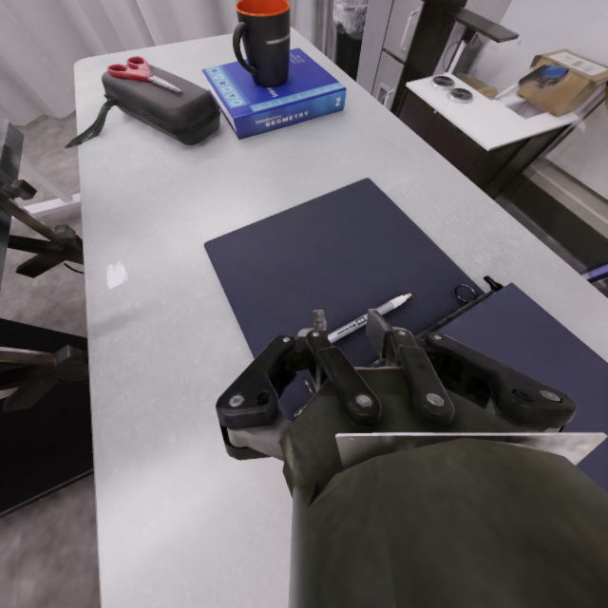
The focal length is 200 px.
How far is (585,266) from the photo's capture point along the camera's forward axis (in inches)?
45.33

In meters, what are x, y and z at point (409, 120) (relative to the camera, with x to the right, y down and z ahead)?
(0.605, -1.049, 1.130)

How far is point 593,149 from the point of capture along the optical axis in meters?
1.040

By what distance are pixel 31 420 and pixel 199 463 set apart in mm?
1027

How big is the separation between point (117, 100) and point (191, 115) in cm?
18.0

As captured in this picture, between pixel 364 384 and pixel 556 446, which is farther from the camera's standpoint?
pixel 364 384

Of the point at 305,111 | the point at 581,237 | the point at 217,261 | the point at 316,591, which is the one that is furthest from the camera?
the point at 581,237

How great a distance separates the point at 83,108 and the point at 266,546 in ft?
2.643

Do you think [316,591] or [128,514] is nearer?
[316,591]

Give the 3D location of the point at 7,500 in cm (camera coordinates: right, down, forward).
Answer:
(-91.7, 60.6, 61.1)

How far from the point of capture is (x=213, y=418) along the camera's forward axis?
20.2 cm

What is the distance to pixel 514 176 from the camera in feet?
3.902

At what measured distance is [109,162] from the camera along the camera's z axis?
1.167ft

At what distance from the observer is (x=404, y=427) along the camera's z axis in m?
0.068

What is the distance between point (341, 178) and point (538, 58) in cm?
163.8

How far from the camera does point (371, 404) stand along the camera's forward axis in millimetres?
70

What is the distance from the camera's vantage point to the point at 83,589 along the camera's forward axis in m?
0.665
